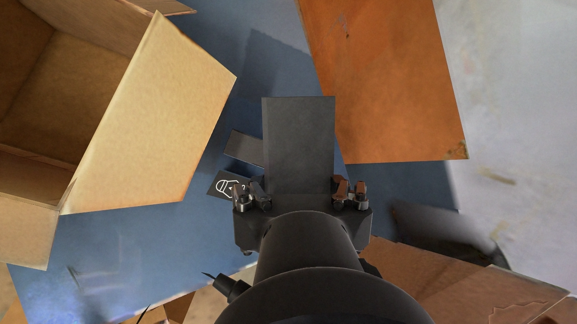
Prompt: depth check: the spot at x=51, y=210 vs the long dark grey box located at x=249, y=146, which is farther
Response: the long dark grey box located at x=249, y=146

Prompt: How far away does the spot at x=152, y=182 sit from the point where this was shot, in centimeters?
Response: 31.5 cm

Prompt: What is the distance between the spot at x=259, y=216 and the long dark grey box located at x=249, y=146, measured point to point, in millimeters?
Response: 417 mm

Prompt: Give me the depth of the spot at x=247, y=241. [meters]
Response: 0.115 m

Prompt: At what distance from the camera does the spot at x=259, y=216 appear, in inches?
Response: 4.5 in

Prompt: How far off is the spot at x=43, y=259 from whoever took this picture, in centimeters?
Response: 28.2 cm

